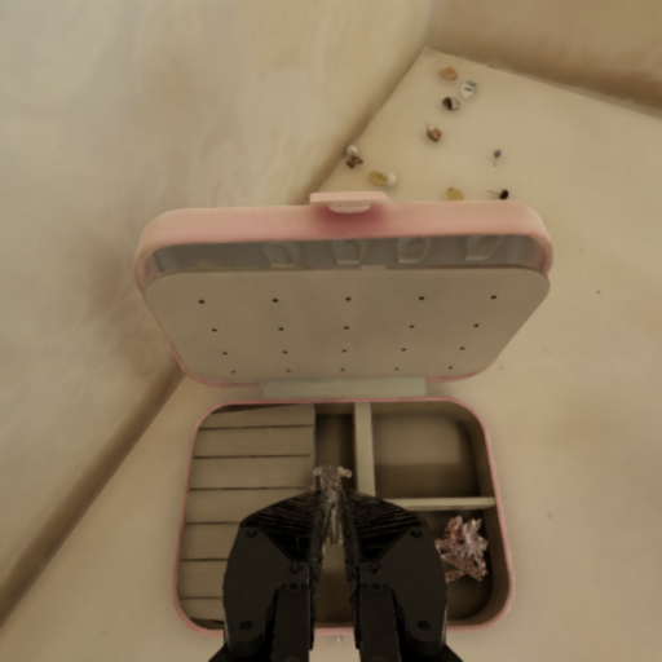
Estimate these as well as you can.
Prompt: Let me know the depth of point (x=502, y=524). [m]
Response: Looks like 0.216m.

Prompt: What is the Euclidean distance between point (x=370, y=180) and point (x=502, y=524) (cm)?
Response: approx 26.1cm

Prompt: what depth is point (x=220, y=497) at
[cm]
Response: I'd say 22.4cm.

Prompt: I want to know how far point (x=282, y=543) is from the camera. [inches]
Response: Depth: 5.5in.

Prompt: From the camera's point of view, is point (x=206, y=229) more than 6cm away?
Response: Yes.

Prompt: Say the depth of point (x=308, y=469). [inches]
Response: Point (x=308, y=469) sits about 9.0in away.

